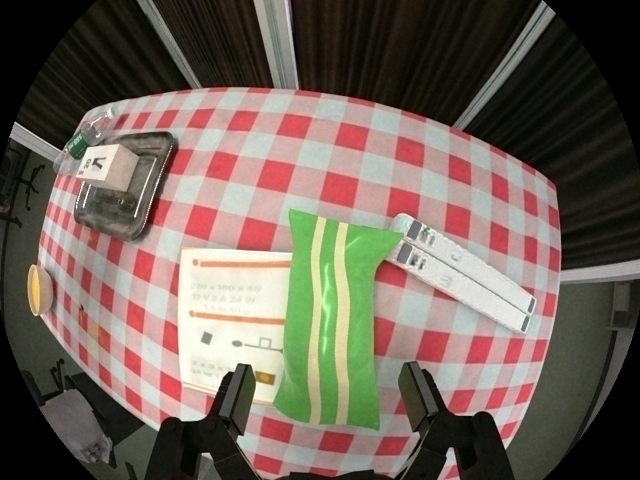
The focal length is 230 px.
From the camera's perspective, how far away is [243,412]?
8.5 cm

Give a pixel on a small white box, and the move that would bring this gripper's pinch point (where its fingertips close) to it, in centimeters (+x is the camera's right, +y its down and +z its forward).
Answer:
(115, 176), offset (-31.7, -17.2, 11.8)

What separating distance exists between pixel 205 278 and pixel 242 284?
0.043 m

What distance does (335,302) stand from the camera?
0.533 ft

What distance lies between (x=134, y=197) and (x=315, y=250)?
309 mm

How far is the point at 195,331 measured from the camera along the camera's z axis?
200 millimetres

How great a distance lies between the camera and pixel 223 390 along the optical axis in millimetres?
89

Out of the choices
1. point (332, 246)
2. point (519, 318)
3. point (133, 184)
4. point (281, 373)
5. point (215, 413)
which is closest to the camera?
point (215, 413)

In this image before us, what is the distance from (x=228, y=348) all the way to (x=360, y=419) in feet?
0.475

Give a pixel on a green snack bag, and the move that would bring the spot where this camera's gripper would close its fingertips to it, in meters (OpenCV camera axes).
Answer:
[320, 320], offset (-0.004, -0.015, 0.046)

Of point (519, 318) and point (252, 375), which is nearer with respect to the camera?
point (252, 375)

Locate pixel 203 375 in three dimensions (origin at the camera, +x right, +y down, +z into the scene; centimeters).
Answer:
(-12.6, 14.7, 19.1)

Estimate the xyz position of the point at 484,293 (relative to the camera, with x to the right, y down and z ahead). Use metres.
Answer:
(0.204, 0.066, 0.222)

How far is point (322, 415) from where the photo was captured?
0.160 m

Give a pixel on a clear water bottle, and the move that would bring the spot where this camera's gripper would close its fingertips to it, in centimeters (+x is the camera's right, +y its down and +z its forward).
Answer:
(93, 137), offset (-46.4, -28.3, 14.0)

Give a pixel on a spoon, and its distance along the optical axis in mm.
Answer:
(126,202), 264 mm

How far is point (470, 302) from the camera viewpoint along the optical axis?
8.72 inches

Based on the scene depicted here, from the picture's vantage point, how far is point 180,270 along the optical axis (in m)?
0.211

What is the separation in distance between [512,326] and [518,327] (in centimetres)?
1.4

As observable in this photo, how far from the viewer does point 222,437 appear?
2.37 inches

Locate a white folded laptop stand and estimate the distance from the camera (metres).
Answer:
[439, 264], 0.228 metres

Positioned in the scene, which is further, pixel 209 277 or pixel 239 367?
pixel 209 277
